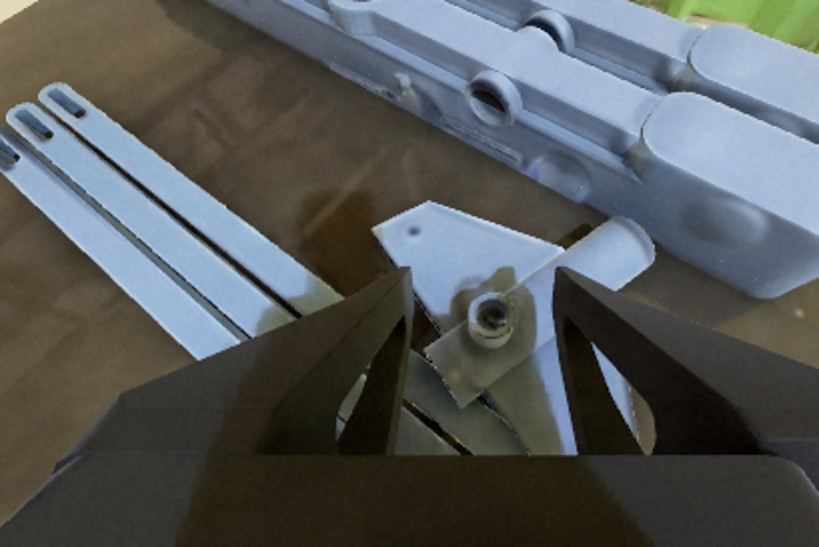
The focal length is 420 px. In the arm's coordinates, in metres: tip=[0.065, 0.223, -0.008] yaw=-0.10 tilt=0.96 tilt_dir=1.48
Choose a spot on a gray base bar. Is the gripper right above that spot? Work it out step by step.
Gray base bar: pixel (683, 189)
Going straight down, the gripper lands at: (482, 296)
Gap right in the image ≈ 0.070 m
Gap up in the image ≈ 0.038 m
Image right, in the arm's axes = (cos(yaw), sin(yaw)) = (cos(-0.10), sin(-0.10)) = (0.995, -0.100)
Image up, in the arm's axes = (-sin(yaw), cos(yaw)) = (0.100, 0.995)
Move = gap right × image right + gap up × image up = 0.070 × (0.995, -0.100) + 0.038 × (0.100, 0.995) = (0.073, 0.031) m
Goal = tip + move = (0.065, 0.223) + (0.073, 0.031) = (0.138, 0.254) m
Distance to move = √(0.073² + 0.031²) = 0.079 m
Lined up (within 0.02 m)? 0.079 ≥ 0.02, so no
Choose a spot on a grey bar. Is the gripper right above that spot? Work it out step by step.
Grey bar: pixel (263, 263)
Going straight down, the gripper lands at: (482, 296)
Gap right in the image ≈ -0.084 m
Gap up in the image ≈ 0.022 m
Image right, in the arm's axes = (cos(yaw), sin(yaw)) = (cos(-0.10), sin(-0.10)) = (0.995, -0.100)
Image up, in the arm's axes = (-sin(yaw), cos(yaw)) = (0.100, 0.995)
Move = gap right × image right + gap up × image up = -0.084 × (0.995, -0.100) + 0.022 × (0.100, 0.995) = (-0.081, 0.030) m
Goal = tip + move = (0.065, 0.223) + (-0.081, 0.030) = (-0.016, 0.253) m
Distance to move = √((-0.081)² + 0.030²) = 0.086 m
Lined up (within 0.02 m)? 0.086 ≥ 0.02, so no
